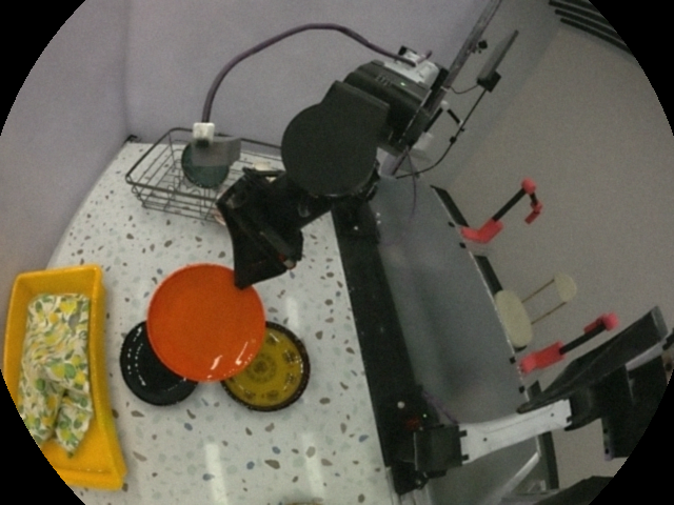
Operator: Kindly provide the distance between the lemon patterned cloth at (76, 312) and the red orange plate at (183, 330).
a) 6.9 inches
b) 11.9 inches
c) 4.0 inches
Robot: b)
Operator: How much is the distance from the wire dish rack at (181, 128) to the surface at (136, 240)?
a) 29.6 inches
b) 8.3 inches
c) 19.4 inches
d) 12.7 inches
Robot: d)
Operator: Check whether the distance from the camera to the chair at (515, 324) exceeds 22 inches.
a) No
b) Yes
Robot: b)
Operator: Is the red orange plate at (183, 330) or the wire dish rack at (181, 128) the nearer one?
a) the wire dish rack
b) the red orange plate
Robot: b)
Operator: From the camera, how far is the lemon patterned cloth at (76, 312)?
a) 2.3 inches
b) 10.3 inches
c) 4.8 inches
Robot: b)
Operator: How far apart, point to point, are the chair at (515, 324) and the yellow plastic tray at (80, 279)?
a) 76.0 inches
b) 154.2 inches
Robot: a)
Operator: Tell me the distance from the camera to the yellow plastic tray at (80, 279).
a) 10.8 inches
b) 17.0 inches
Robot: a)
